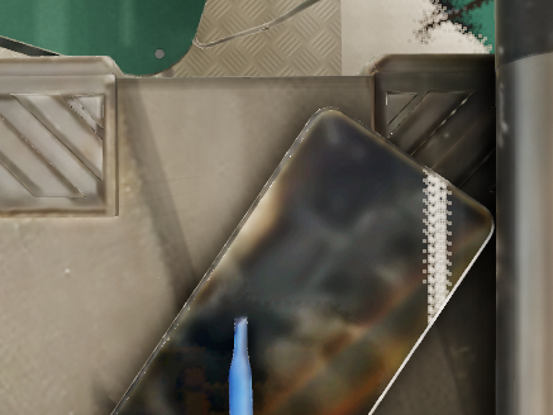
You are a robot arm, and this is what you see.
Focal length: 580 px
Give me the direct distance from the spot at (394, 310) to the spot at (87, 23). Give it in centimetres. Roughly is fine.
59 cm.
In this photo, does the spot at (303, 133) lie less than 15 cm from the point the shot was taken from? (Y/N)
N.
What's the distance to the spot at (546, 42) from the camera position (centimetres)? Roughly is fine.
18 cm.
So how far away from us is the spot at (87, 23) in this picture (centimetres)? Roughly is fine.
66 cm.
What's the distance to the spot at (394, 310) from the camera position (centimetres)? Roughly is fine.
20 cm.
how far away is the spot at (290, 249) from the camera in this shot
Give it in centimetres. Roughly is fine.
20 cm.
